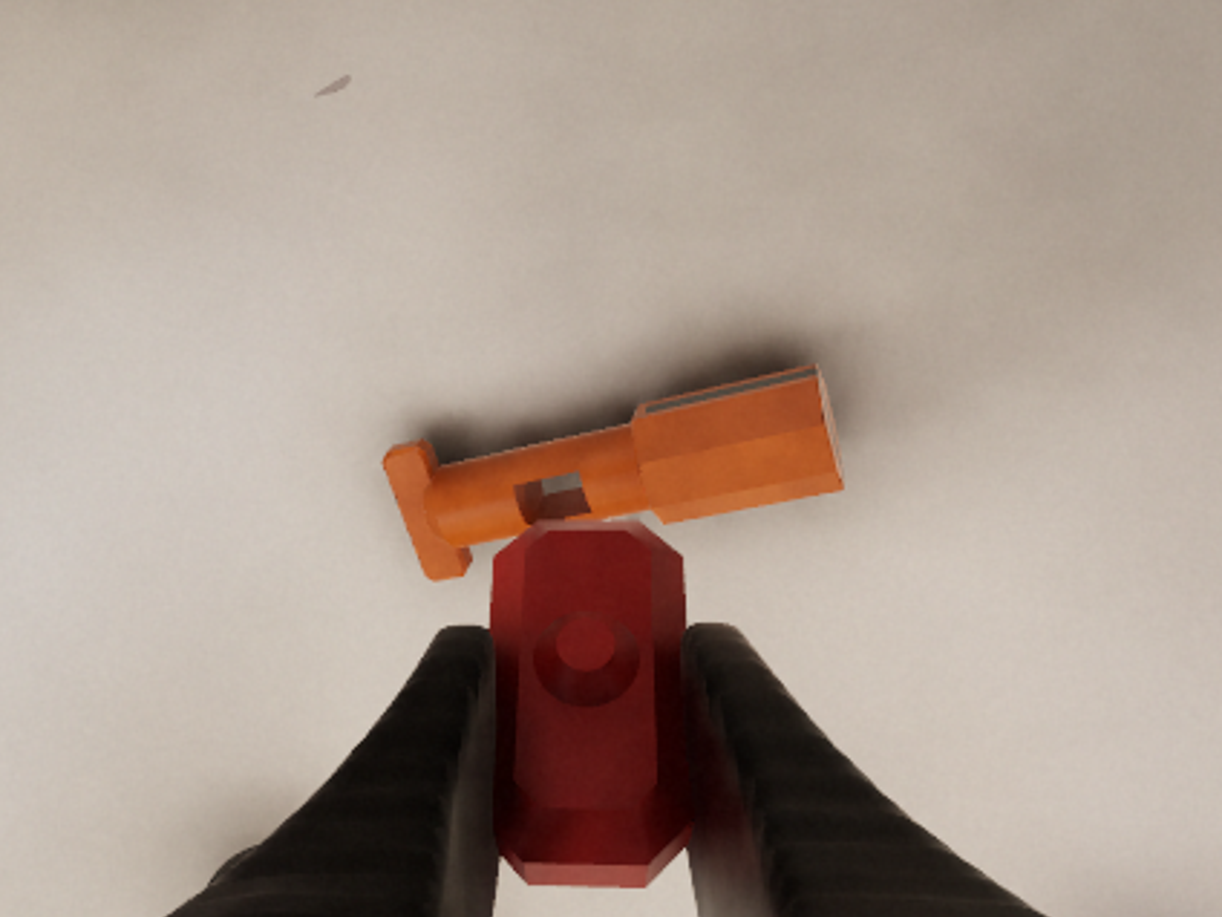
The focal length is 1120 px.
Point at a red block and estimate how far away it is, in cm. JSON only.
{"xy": [586, 803], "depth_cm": 10.8}
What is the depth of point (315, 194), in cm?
19.1
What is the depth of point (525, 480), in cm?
18.6
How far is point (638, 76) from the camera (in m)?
0.175
